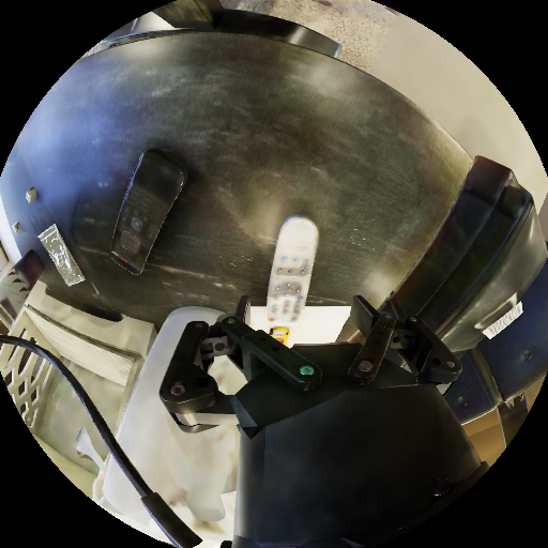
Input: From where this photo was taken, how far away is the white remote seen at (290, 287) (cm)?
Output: That's 22.3 cm.
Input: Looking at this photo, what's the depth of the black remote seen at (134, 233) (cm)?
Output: It's 17.4 cm away.
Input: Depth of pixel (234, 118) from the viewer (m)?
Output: Roughly 0.129 m from the viewpoint.
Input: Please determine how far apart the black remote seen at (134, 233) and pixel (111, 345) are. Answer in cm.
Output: 24.8 cm
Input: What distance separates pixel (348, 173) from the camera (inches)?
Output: I'd say 6.4 in.
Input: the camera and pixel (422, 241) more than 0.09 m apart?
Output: yes
